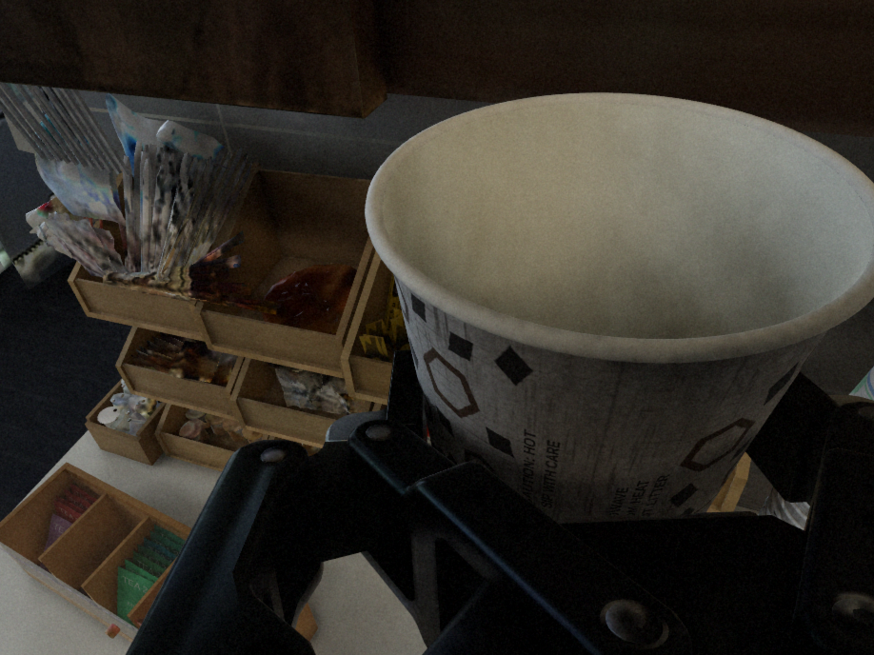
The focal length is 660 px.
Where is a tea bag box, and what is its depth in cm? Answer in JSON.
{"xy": [111, 559], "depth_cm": 70.5}
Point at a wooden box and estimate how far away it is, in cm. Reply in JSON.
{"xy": [131, 444], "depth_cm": 89.2}
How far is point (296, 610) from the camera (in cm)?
11.4
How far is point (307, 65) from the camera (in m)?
0.239
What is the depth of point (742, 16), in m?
0.195
